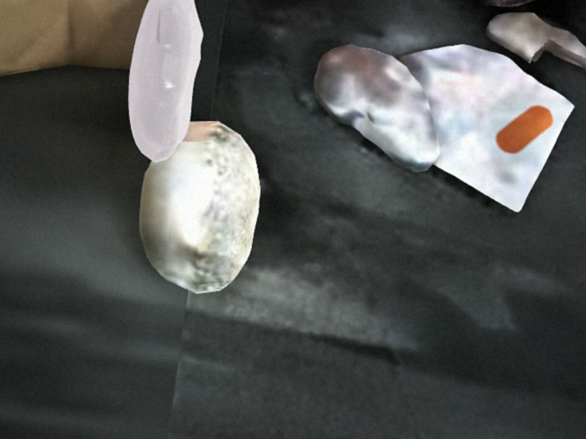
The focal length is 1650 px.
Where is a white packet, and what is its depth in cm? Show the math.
Position in the image: (477, 140)
Edges: (321, 59), (551, 149)
Apparent size = sqrt((551 - 321)^2 + (149 - 59)^2) = 247 px
True size: about 13.4 cm
Distance from the camera = focal length * true size / apparent size = 1650 * 13.4 / 247 = 89.5 cm
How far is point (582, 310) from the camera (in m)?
0.859
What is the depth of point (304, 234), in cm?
87.2
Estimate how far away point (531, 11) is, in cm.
95.2
